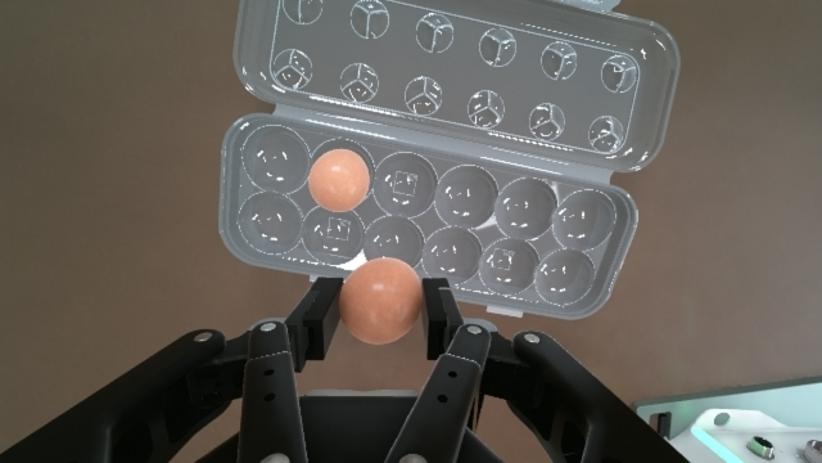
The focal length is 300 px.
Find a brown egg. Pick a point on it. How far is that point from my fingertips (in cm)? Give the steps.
Where the fingertips would meet: at (382, 291), depth ≈ 16.6 cm
Brown egg: at (385, 309), depth ≈ 13.2 cm
Forward = object depth - fingertip depth = 13.2 - 16.6 = -3.4 cm
Right of the fingertips ≈ 0.4 cm
Down from the fingertips ≈ 0.1 cm
Total distance = sqrt(forward^2 + right^2 + down^2) = sqrt((-3.4)^2 + 0.4^2 + 0.1^2) = 3.4 cm
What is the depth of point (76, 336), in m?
0.272
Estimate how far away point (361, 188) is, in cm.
20.0
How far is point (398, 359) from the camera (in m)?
0.286
